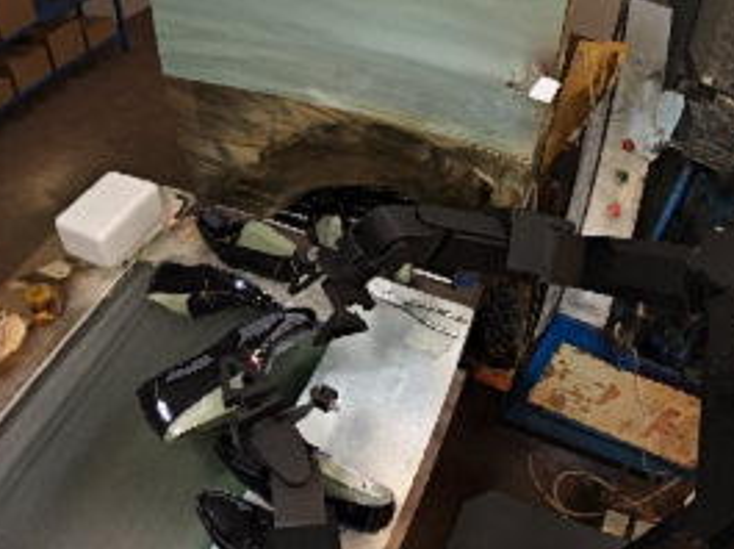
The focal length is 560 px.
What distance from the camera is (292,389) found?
944 mm

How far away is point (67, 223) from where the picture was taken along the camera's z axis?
1.045 meters

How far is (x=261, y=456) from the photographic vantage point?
0.601 m

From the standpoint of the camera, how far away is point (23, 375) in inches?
35.16

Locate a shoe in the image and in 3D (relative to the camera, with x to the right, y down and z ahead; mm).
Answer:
(203, 281), at (-297, 12, 986)

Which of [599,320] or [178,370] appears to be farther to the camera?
[599,320]

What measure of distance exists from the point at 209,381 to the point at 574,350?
3.035 ft

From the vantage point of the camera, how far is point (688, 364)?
1389mm

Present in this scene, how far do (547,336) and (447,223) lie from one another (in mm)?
656

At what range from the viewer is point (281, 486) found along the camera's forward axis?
23.11 inches

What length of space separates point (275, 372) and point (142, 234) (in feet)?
1.513

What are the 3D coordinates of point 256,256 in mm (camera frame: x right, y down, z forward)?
(-215, -36, 1070)

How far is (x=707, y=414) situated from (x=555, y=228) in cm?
43.1

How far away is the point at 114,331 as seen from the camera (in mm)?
996

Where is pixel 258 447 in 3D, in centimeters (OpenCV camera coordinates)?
(-12.0, 19.8, 60.8)

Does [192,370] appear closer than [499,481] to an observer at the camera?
Yes

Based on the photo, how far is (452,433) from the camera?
170.2 centimetres

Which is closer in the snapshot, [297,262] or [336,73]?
[297,262]
